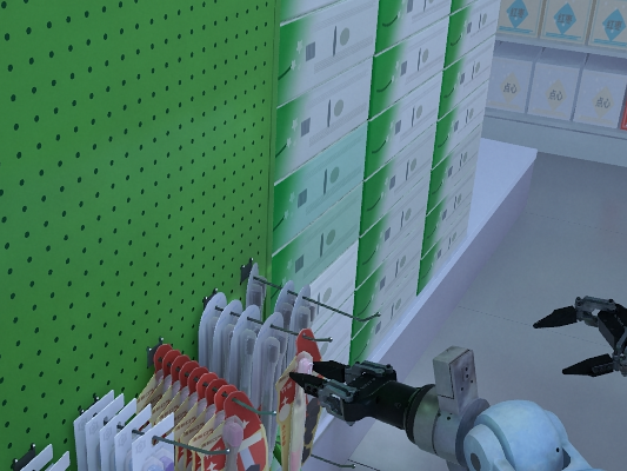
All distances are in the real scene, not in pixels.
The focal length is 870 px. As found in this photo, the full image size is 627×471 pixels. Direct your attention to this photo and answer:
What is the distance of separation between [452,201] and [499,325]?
1.573ft

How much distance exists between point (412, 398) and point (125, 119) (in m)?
0.425

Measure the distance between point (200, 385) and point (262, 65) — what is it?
0.412 m

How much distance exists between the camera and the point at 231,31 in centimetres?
101.4

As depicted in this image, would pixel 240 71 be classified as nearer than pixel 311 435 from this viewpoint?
Yes

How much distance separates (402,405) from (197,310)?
0.301 metres

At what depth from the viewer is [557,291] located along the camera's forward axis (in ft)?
9.149

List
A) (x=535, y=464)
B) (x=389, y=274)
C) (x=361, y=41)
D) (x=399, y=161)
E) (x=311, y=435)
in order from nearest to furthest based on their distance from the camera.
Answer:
(x=535, y=464) → (x=311, y=435) → (x=361, y=41) → (x=399, y=161) → (x=389, y=274)

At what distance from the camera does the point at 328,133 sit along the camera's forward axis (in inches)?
57.84

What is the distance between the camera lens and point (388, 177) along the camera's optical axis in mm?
1803

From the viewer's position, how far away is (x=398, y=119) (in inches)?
69.58

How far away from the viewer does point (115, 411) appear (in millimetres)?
930

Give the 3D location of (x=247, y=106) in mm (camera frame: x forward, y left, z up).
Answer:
(1098, 84, 163)

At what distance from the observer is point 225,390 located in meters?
0.983

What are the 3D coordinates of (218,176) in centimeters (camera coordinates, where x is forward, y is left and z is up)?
(107.0, 11.8, 7.3)

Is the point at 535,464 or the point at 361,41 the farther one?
the point at 361,41

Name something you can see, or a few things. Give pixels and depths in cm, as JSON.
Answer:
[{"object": "green pegboard rack", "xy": [79, 27], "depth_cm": 76.3}]

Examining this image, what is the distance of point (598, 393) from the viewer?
7.576ft
